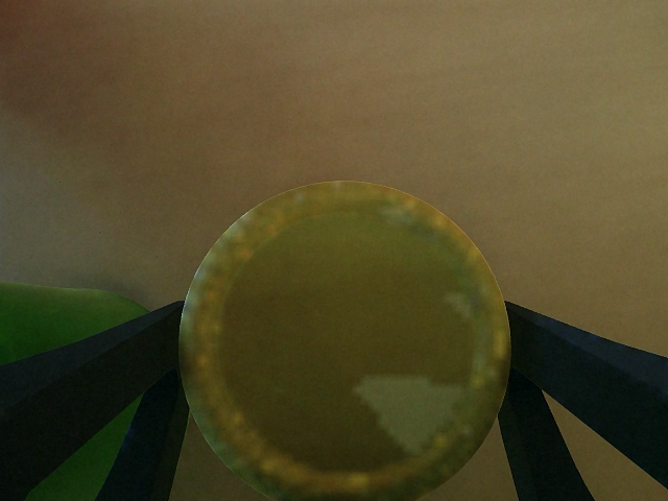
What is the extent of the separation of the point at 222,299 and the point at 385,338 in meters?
0.026

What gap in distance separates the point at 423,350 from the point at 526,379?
2.7 cm

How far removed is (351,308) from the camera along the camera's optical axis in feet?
0.288

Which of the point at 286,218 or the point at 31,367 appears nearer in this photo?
the point at 31,367

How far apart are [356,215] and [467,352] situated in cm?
2.8

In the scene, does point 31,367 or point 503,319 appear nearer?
point 31,367

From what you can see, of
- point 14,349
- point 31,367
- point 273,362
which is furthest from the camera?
point 14,349

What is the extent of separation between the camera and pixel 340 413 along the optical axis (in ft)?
0.275

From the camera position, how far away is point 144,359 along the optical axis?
3.34 inches

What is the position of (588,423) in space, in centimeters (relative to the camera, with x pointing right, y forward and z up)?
(3.3, 7.3, -2.2)

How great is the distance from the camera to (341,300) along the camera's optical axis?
0.289 ft

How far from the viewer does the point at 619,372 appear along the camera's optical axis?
6.5 cm

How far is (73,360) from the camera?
0.069 metres

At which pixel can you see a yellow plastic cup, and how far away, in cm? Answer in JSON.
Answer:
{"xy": [352, 315], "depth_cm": 8.8}

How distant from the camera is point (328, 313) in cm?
8.8

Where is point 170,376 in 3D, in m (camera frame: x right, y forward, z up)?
(-0.030, 0.101, -0.023)

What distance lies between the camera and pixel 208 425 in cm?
8.3
